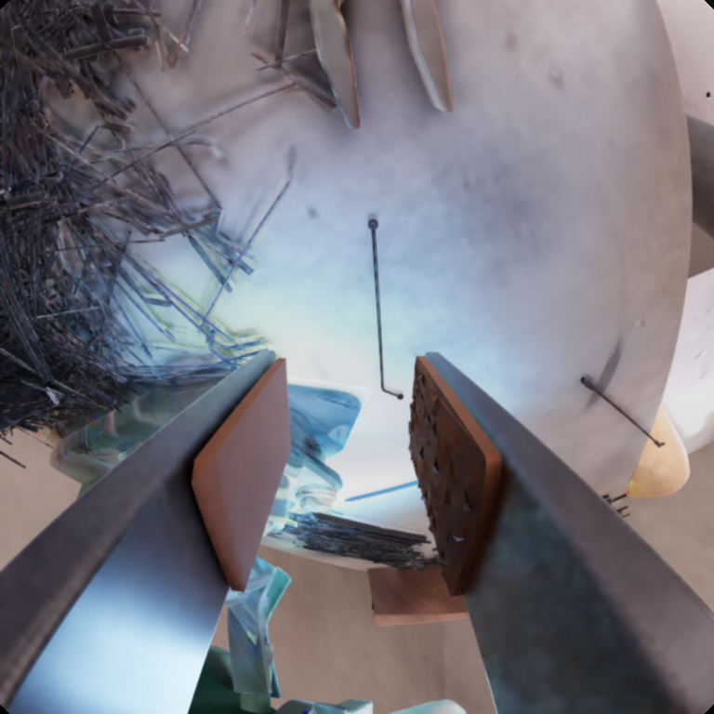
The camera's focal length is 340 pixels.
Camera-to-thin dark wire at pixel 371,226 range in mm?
~98 mm
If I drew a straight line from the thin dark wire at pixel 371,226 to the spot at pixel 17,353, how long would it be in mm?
~184 mm
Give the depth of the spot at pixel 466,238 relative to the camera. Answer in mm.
~102 mm
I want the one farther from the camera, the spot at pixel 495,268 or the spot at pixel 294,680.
the spot at pixel 294,680
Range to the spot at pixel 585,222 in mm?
~93 mm
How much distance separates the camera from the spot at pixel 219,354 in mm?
~136 mm
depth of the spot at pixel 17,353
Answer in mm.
~115 mm
